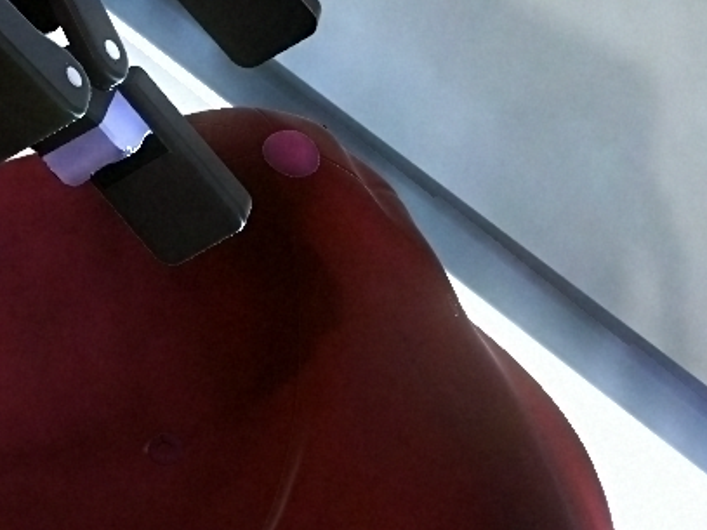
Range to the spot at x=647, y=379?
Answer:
~1161 mm.
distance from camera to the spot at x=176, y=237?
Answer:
~1037 mm.
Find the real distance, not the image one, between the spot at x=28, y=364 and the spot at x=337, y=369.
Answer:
~69 mm.
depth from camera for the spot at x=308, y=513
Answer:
~1052 mm.
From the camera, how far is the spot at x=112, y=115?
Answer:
~1014 mm.
